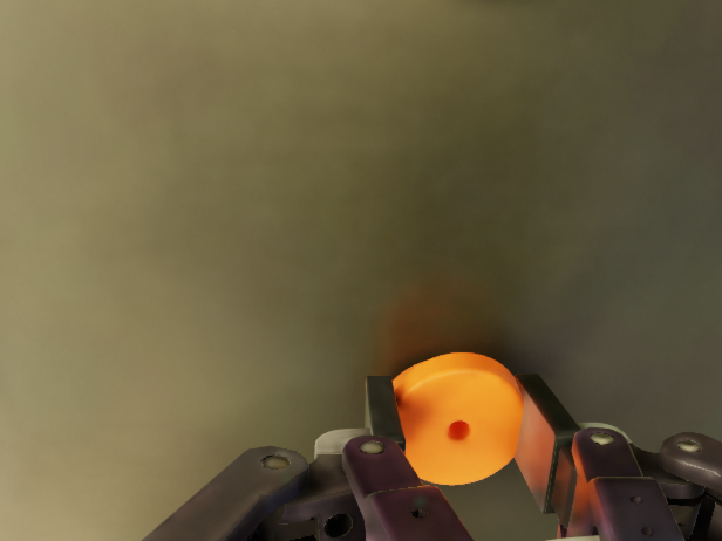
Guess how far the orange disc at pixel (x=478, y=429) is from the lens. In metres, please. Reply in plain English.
Close to 0.159 m.
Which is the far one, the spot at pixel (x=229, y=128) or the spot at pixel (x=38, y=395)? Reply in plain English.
The spot at pixel (x=38, y=395) is further.
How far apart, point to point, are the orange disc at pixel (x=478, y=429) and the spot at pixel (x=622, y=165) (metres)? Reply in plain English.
0.079 m or so.
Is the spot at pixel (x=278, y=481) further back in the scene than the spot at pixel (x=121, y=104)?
no
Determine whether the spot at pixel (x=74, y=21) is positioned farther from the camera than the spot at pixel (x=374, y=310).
no
